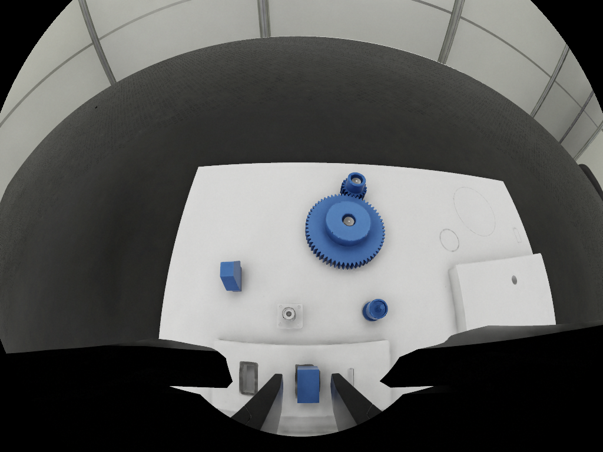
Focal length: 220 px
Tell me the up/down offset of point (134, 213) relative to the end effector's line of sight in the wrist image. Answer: Shift 9.5 centimetres up to line up.
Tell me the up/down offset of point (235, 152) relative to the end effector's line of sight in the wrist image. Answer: Shift 16.2 centimetres up to line up.
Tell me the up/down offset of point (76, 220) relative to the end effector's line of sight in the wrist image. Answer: Shift 9.0 centimetres up to line up.
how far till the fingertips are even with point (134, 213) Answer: Still 9.3 centimetres.
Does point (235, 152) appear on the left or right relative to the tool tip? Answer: left
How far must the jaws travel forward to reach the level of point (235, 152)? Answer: Approx. 13.2 centimetres.
